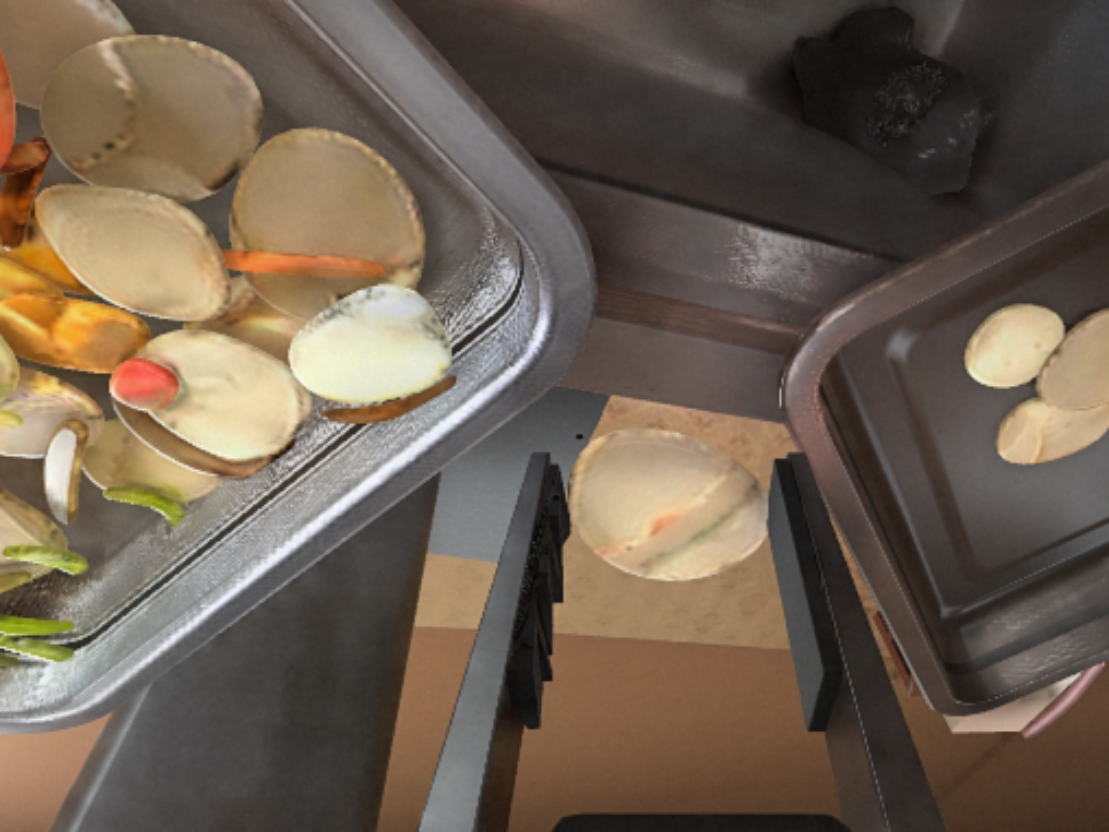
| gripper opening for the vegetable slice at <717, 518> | 4.4 cm |
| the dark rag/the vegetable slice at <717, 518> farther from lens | The dark rag |
